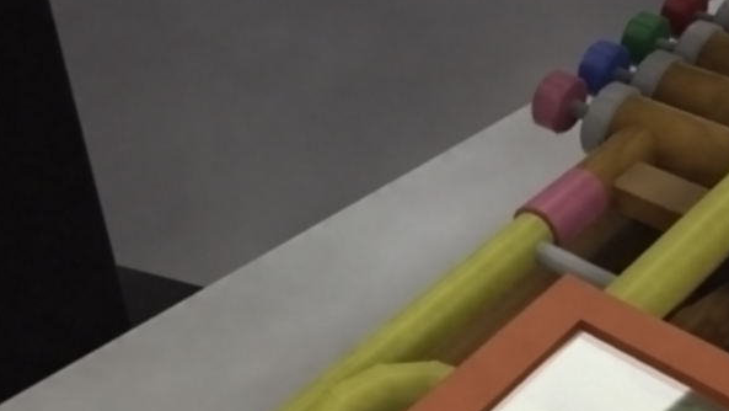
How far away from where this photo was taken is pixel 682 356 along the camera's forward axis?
0.506 ft

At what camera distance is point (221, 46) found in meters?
2.229

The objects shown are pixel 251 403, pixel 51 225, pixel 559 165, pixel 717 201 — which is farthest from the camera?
pixel 51 225

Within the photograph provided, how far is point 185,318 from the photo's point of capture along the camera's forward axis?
0.435m

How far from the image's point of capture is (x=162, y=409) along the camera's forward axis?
0.395 m

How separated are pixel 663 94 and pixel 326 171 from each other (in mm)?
1546

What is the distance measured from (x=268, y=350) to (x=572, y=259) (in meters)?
0.186

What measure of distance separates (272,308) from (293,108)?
1602 millimetres

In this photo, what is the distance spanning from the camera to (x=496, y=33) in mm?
2212

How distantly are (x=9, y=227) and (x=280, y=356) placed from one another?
0.502m

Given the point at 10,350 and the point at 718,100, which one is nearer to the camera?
the point at 718,100

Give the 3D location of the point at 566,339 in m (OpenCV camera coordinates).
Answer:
(0.030, 0.020, 0.160)

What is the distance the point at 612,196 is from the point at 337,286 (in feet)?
0.604

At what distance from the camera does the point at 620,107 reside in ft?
0.994

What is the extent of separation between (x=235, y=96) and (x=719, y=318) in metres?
1.829

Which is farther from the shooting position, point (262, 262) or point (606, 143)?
point (262, 262)

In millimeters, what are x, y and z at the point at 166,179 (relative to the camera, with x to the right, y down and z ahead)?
(-350, -47, 1858)

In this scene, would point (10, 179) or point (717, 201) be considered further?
point (10, 179)

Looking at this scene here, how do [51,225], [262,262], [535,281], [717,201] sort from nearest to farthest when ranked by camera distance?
[717,201] → [535,281] → [262,262] → [51,225]

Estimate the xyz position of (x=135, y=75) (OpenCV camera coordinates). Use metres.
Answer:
(-0.467, -0.264, 2.149)

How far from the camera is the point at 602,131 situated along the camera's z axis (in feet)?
0.995

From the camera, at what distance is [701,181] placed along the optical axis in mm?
289

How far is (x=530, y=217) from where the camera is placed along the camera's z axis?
0.270m
